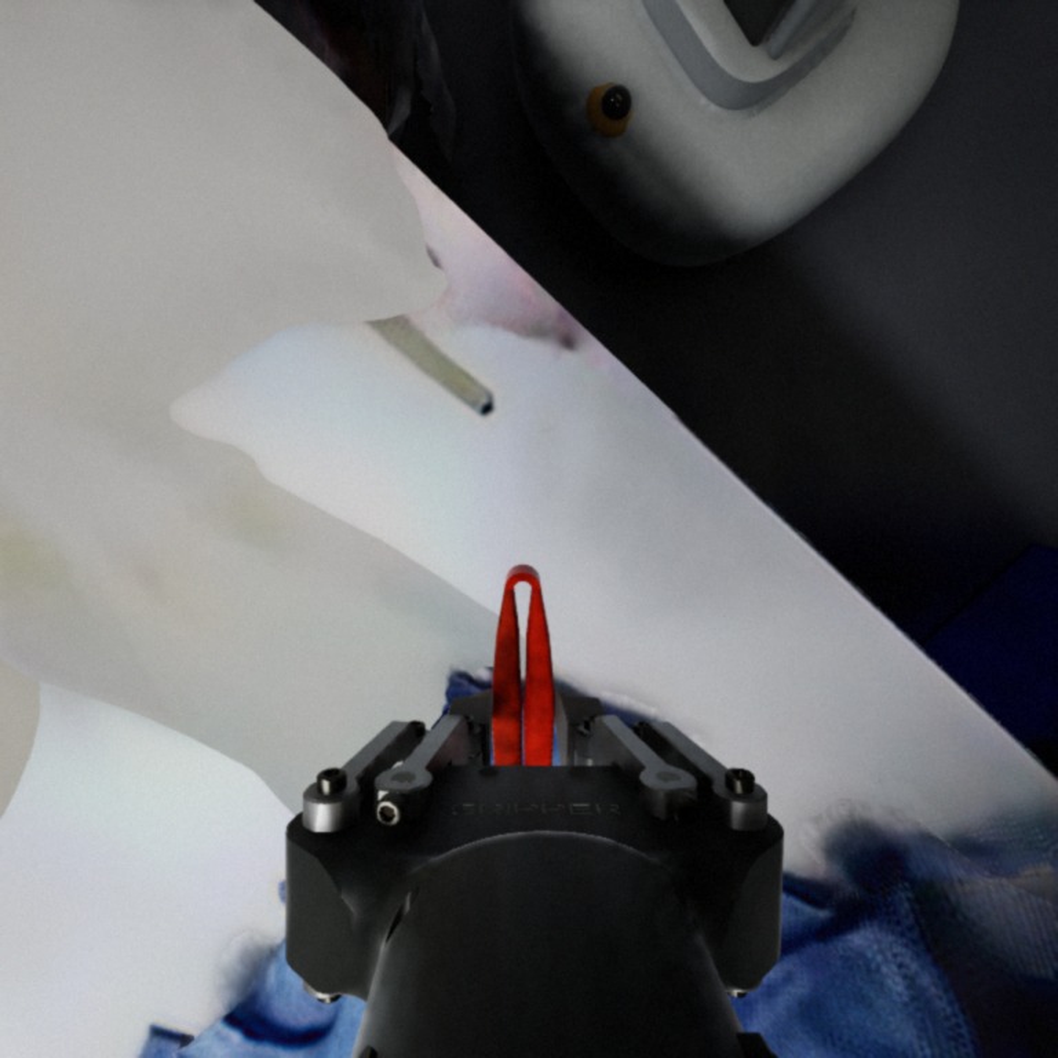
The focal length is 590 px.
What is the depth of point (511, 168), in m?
1.041
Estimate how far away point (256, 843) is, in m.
0.338
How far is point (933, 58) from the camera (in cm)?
79.6
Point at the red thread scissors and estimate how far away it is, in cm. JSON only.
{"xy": [540, 732], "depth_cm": 21.8}
